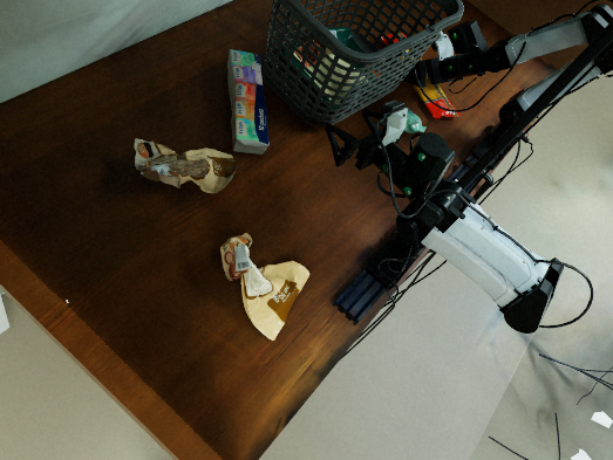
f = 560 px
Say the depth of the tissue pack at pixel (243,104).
Approximately 1212 millimeters
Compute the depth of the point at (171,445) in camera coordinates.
Approximately 869 millimeters
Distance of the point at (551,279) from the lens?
Approximately 1035 millimeters
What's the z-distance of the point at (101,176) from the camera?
Approximately 1081 millimeters
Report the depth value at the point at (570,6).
Approximately 1692 millimeters
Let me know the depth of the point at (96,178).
Approximately 1075 millimeters
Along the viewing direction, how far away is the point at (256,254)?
Approximately 1095 millimeters
